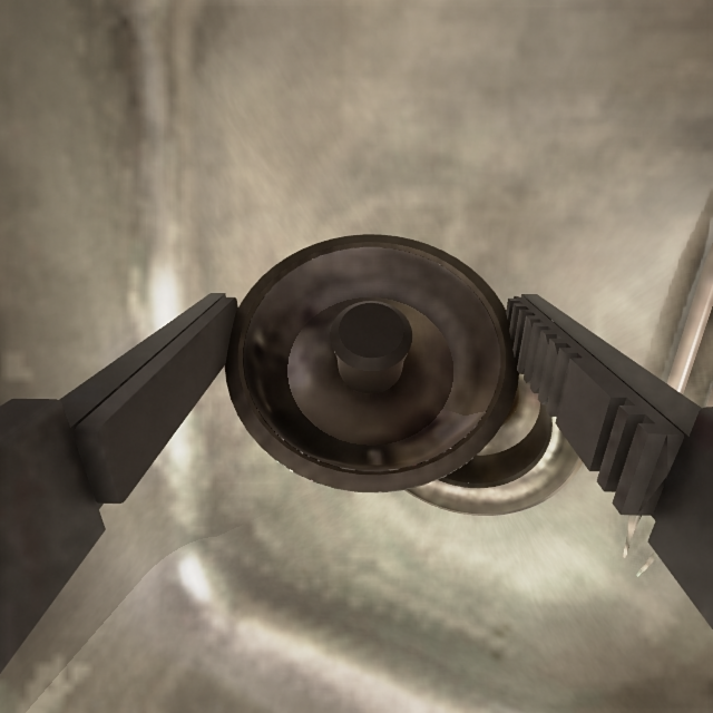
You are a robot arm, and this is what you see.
> Looking at this photo, what's the depth of the metal sink strainer at (334,315)?
Judging by eye, the metal sink strainer at (334,315) is 10.8 centimeters from the camera.
> Is point (709,702) in excess of 30 centimeters from the lens?
No
> Is point (296,516) at a shallower depth than point (452,93)?
No
> How much further away from here is point (618,635) than point (558,367)?
The camera's distance to point (618,635) is greater than its distance to point (558,367) by 12.2 centimeters.
> I want to know how far point (441,300) is from the camera.
Judging by eye, point (441,300) is 10.6 centimeters from the camera.
> how far is the metal sink strainer at (334,315) from point (558,367) in real life
The 3D distance between point (558,367) and the metal sink strainer at (334,315) comes to 5.7 centimeters.
> Work out how far point (583,339) is from the camera's viewpoint.
Point (583,339) lies at roughly 7.1 centimeters from the camera.
> Estimate the real-world distance between point (618,635) and point (441,300).
The direct distance between point (618,635) and point (441,300) works out to 19.2 centimeters.
